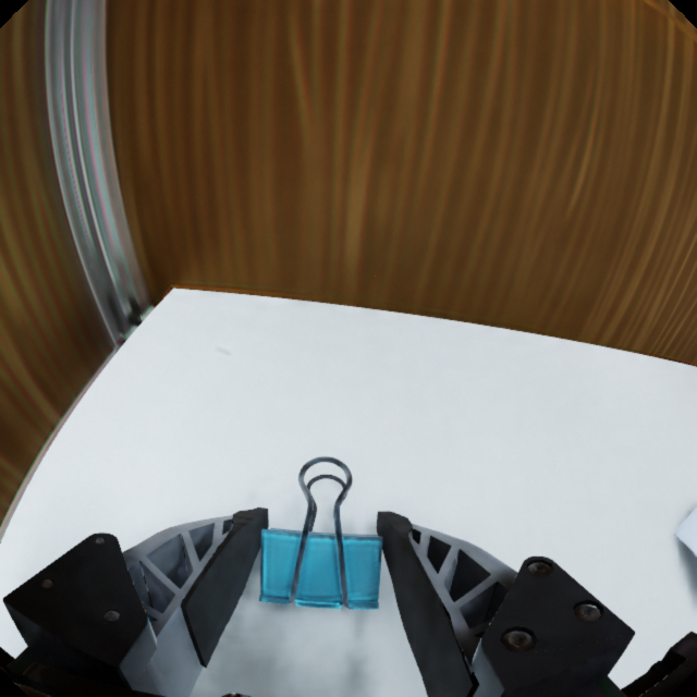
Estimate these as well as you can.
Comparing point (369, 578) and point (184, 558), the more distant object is point (369, 578).
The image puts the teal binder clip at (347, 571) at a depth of 93 millimetres.
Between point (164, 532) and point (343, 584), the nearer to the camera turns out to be point (164, 532).
